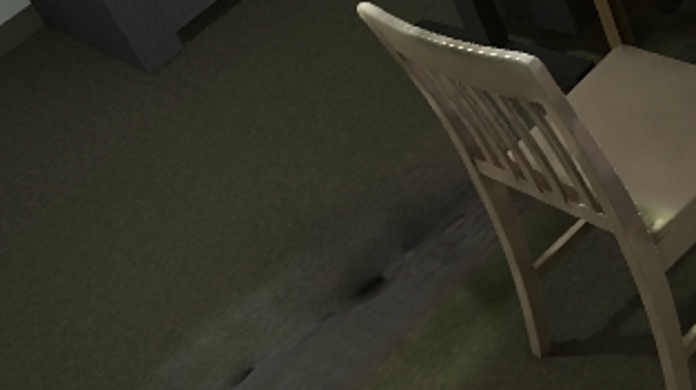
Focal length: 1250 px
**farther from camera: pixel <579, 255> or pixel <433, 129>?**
pixel <433, 129>

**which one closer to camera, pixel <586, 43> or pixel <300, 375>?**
pixel <300, 375>

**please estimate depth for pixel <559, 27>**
3.17 m

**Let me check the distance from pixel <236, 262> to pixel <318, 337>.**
0.43 m

